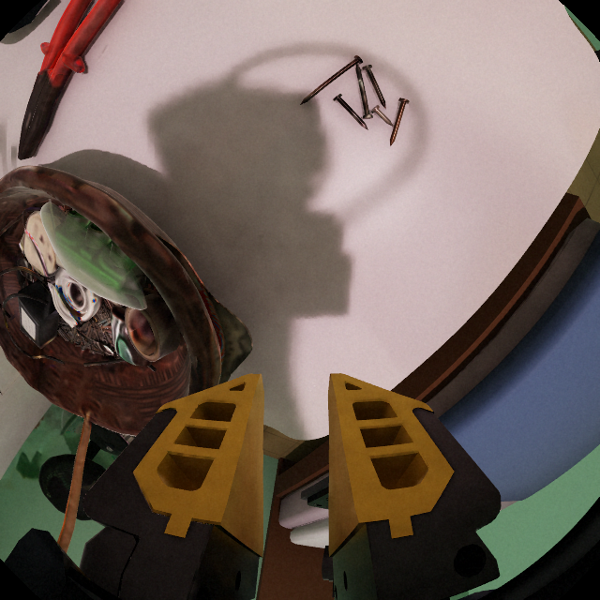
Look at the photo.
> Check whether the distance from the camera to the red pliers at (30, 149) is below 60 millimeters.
No
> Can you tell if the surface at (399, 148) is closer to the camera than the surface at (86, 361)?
Yes
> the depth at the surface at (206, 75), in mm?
Approx. 116 millimeters
